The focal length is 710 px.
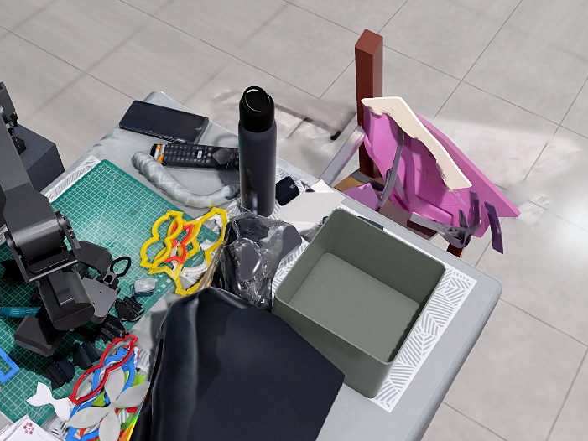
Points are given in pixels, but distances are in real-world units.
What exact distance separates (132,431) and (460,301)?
0.588 m

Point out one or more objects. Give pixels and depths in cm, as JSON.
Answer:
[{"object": "white paper", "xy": [309, 214], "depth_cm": 134.0}, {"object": "grey-green plastic tub", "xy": [355, 308], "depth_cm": 123.0}, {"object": "black looped bow", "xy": [60, 376], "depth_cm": 112.8}]

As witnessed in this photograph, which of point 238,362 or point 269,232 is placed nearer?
point 238,362

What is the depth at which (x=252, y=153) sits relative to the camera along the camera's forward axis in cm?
116.5

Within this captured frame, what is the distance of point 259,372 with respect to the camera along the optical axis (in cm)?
107.4

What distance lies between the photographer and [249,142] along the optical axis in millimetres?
1144

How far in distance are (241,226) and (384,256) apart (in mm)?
246

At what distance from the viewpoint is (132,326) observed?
3.919 ft

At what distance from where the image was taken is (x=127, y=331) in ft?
3.901

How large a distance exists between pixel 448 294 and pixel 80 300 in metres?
0.637

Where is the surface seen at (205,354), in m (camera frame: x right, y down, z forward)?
(-0.132, 0.200, 1.067)

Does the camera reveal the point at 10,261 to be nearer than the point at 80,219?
Yes

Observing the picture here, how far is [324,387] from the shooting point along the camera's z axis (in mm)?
1072

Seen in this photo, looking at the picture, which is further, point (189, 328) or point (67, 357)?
point (67, 357)

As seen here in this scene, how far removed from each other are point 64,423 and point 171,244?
349 mm

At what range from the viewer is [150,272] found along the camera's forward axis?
1251 millimetres

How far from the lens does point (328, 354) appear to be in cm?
111.6

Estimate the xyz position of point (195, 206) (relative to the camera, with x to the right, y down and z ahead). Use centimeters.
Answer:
(-18.5, -2.6, 133.0)
